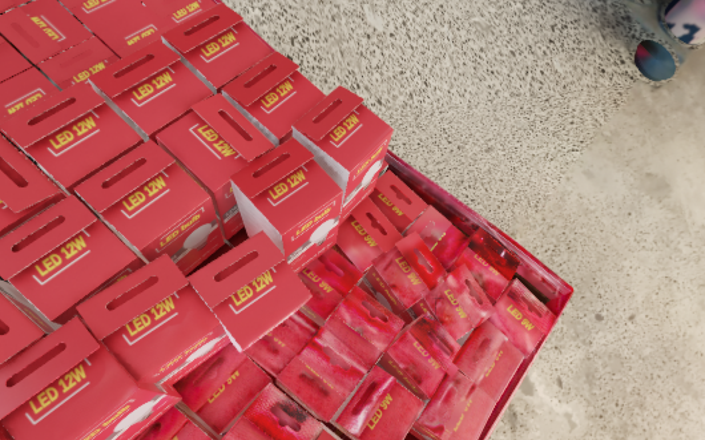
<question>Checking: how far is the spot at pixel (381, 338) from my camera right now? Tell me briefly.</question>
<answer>The depth is 0.385 m.</answer>
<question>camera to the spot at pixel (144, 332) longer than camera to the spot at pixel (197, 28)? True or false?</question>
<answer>False</answer>
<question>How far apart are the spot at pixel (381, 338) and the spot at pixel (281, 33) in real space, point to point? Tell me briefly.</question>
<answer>Straight line: 1.557 m.</answer>
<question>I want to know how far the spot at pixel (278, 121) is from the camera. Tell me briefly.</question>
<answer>Maybe 0.348 m.</answer>
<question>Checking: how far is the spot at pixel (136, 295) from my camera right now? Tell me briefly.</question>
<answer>0.282 m from the camera.</answer>
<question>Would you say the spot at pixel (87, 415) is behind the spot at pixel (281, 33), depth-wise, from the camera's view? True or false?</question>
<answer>False</answer>
